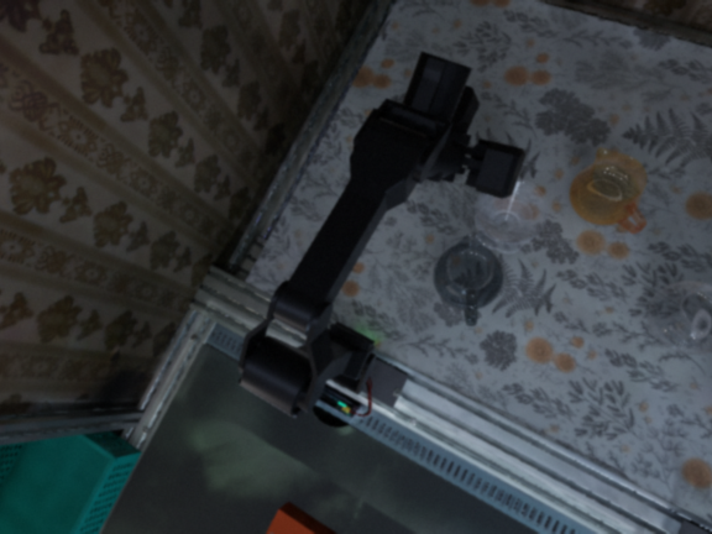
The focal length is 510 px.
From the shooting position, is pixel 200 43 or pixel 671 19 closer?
pixel 200 43

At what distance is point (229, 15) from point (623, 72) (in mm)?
664

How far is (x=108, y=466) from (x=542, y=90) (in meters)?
0.96

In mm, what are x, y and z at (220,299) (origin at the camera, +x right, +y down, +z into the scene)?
(-250, 60, 928)

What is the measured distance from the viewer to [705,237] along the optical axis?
0.83 metres

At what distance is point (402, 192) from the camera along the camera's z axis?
0.51 metres

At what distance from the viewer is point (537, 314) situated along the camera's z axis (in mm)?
839

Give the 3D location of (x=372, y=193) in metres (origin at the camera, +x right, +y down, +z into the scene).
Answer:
(0.015, -0.070, 0.489)

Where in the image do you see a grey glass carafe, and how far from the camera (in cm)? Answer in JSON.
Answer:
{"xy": [481, 276], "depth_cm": 86.1}

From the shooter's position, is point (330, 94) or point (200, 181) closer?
point (200, 181)

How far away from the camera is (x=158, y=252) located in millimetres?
785

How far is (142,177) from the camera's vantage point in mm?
681

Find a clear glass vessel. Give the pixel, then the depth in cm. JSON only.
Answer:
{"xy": [689, 314], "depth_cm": 80.2}

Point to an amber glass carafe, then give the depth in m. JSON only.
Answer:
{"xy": [623, 182], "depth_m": 0.859}

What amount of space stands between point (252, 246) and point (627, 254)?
2.085 ft

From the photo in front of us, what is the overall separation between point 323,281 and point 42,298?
386mm

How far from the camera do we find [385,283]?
34.90 inches

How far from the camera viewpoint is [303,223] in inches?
36.77

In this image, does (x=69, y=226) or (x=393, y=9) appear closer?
(x=69, y=226)

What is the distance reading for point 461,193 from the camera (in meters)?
0.90
